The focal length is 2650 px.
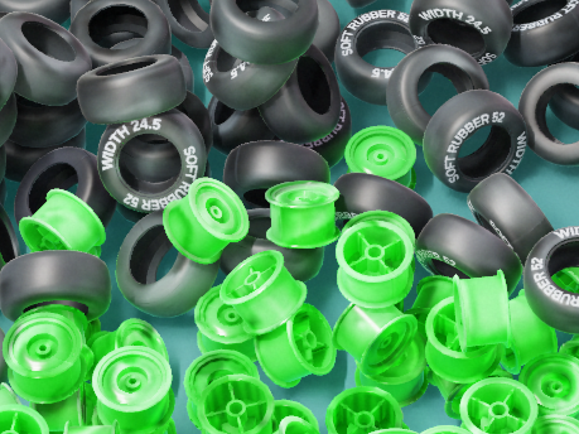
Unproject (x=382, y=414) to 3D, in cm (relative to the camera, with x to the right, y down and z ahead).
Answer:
(4.1, 8.6, 115.9)

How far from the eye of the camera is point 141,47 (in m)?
1.275

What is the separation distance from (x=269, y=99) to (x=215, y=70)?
30mm

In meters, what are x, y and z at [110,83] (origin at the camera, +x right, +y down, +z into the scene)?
(-0.081, -0.060, 1.208)

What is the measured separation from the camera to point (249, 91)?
4.036ft

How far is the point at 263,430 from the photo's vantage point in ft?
3.777

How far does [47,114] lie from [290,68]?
0.118 meters

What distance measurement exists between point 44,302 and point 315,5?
0.184m

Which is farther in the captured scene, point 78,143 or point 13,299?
point 78,143

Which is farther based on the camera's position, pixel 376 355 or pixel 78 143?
pixel 78 143

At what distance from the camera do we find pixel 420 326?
1216 mm

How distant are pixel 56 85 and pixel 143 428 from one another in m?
0.181

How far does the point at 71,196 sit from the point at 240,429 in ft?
0.445

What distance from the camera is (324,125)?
1253 millimetres

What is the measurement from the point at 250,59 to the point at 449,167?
108 mm

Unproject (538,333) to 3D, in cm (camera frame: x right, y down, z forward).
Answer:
(11.1, 5.2, 118.7)

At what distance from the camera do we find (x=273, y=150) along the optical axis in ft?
4.025

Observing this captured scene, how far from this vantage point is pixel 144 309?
1216 mm

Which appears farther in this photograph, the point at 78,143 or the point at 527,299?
the point at 78,143

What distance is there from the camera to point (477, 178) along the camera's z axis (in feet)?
4.125

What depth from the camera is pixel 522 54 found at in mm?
1286
